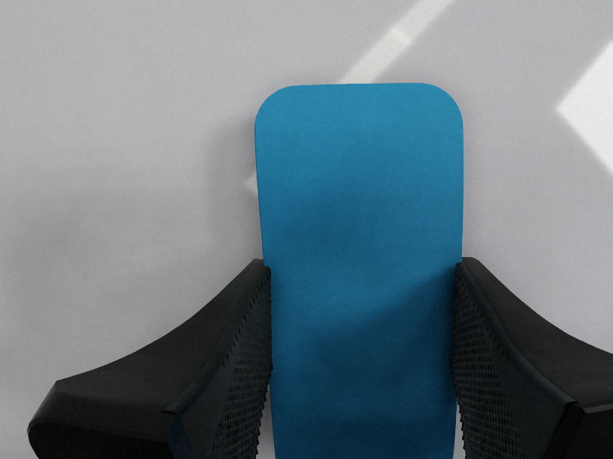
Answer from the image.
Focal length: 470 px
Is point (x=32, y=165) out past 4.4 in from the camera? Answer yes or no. yes
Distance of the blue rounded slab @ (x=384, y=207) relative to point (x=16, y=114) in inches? approx. 5.4 in
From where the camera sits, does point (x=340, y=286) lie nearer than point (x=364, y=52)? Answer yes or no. yes
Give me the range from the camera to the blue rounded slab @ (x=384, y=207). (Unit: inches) approx. 4.2 in
